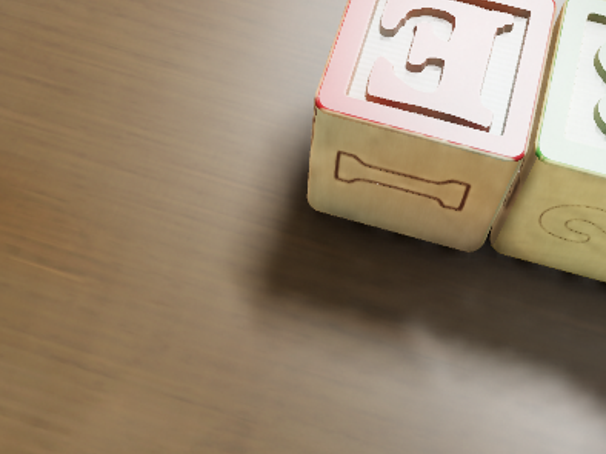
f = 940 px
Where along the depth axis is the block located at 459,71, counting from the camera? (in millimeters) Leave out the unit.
132
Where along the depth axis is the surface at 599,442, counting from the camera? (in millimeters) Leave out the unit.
141
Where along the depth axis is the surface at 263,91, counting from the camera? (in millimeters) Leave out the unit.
166
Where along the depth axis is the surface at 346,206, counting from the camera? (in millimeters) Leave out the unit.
151
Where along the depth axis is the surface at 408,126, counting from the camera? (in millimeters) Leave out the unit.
127
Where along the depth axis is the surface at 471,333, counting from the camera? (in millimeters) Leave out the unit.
148
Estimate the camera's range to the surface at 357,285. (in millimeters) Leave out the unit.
150
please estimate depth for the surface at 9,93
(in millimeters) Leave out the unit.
164
